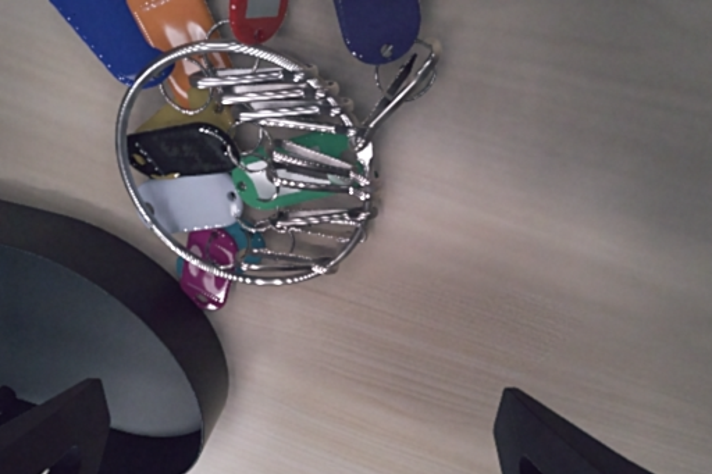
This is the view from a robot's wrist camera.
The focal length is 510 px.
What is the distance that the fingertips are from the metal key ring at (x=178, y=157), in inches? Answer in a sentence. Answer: From the fingertips, the distance to the metal key ring at (x=178, y=157) comes to 4.0 in.
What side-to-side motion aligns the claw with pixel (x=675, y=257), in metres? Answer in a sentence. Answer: Seen from the wrist camera, pixel (x=675, y=257) is offset from the fingertips by 0.113 m right.
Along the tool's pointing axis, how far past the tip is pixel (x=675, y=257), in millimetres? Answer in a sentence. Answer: For the fingertips to be even with pixel (x=675, y=257), the arm must advance 52 mm.
